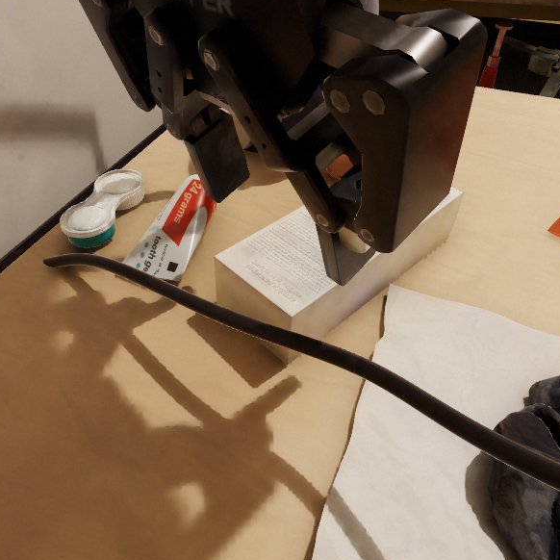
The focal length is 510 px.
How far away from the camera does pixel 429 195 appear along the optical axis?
0.136 m

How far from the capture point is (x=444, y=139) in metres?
0.119

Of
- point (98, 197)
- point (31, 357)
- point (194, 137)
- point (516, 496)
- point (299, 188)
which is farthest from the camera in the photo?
point (98, 197)

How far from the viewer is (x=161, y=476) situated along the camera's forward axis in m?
0.193

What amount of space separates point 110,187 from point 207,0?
0.653 ft

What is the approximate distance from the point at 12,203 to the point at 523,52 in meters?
1.128

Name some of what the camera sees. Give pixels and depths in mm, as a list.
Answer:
- black cable (483, 438): 146 mm

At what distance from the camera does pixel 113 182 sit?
0.304 meters

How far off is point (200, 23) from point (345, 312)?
151 millimetres

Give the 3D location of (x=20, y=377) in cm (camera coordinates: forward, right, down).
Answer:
(22.1, -11.5, 4.3)

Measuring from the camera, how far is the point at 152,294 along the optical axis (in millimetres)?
259

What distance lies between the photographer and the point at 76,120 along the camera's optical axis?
1335 millimetres

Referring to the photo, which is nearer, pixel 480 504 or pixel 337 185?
pixel 337 185

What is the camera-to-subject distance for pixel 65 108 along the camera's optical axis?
1.284 meters

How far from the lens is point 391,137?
0.106m

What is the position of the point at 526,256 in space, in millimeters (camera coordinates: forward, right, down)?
(288, 136, -14)

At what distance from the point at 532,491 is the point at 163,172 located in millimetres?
271

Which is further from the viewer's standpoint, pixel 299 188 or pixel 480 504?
pixel 480 504
